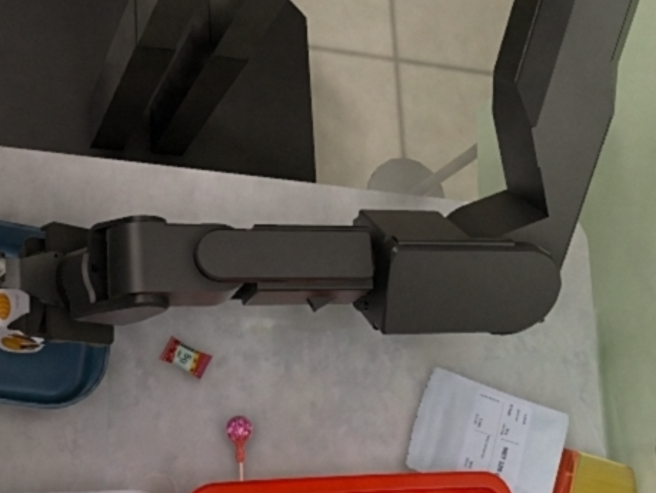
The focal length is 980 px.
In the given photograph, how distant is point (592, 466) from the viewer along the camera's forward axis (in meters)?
1.137

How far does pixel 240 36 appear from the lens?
1.236 meters

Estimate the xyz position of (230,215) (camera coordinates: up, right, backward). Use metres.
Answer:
(0.033, -0.104, -1.076)

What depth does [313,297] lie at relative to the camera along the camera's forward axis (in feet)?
2.763

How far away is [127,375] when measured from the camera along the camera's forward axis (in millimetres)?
986

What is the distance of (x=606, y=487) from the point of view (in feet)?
3.727

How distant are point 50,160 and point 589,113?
21.06 inches

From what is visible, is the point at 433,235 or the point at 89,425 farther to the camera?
the point at 89,425

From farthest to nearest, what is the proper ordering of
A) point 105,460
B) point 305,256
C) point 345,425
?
point 345,425, point 105,460, point 305,256

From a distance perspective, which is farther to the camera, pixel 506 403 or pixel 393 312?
pixel 506 403

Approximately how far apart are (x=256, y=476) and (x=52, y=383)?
0.736 feet

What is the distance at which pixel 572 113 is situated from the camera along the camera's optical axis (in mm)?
827

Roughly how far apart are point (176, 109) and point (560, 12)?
0.756 metres

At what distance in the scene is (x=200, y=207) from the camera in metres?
1.065

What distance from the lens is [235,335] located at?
40.93 inches

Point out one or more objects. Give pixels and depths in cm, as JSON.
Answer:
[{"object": "red plastic basket", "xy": [489, 490], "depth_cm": 98.7}, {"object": "spaghetti pack", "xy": [593, 477], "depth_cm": 113.3}, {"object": "white pouch", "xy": [530, 457], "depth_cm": 110.3}]

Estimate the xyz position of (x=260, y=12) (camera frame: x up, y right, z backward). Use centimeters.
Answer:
(27.3, -7.8, -118.1)

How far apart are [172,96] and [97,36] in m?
0.229
